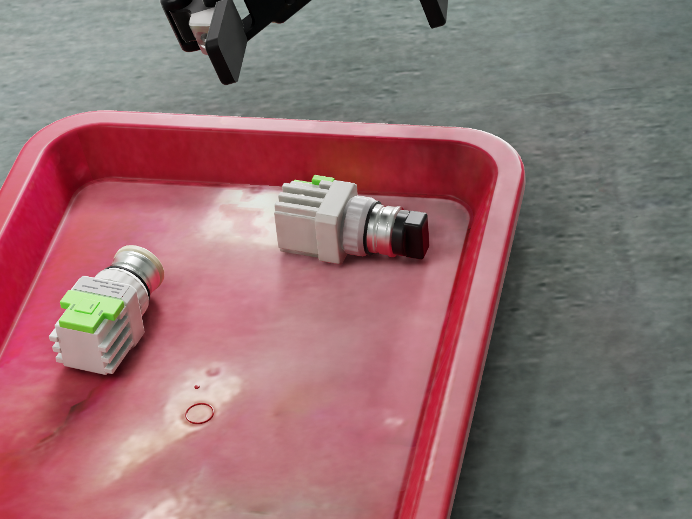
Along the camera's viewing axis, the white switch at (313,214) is 101 cm out.
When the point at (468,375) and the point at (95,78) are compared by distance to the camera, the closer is the point at (468,375).
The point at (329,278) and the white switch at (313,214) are 3 cm apart.
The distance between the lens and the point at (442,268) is 101 cm.
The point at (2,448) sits 95 cm from the camera.
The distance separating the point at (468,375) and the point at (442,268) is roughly 10 cm.
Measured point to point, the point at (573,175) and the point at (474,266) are 11 cm apart.
